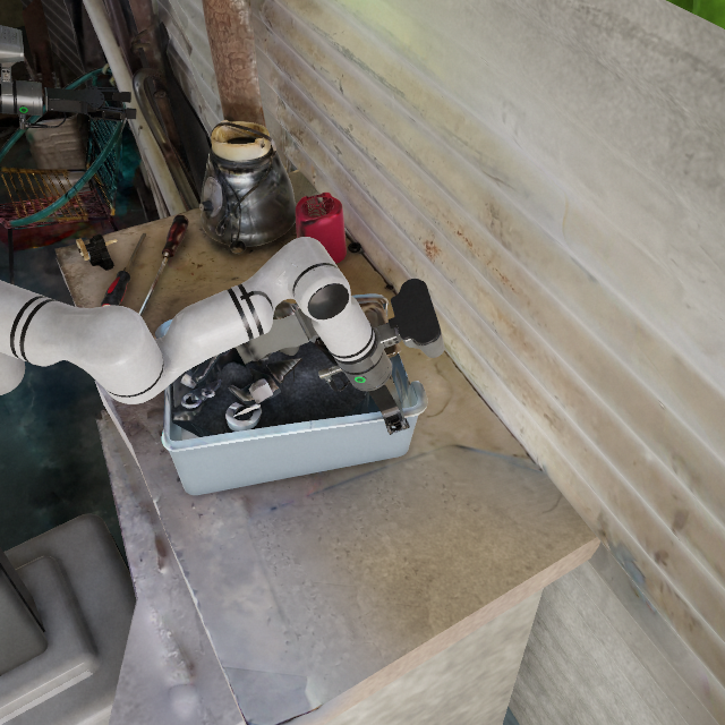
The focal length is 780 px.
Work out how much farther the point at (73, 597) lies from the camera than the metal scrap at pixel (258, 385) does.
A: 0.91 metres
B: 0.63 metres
B

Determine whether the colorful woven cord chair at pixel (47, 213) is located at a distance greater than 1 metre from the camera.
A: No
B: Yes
B

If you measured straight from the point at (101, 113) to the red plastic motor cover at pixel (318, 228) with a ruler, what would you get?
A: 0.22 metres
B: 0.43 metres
B

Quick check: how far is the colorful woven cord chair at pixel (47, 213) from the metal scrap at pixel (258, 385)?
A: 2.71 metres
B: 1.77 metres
B

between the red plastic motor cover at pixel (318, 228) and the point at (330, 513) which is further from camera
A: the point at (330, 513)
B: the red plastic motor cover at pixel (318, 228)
B

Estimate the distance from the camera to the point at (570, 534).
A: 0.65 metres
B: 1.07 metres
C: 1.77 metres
B

